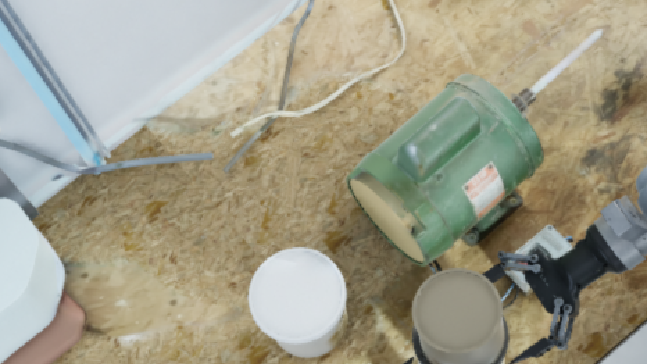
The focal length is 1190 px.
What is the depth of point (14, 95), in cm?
156.6
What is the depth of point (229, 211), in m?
1.736
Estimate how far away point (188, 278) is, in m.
1.703
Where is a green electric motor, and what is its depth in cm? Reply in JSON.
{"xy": [463, 175], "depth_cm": 153.2}
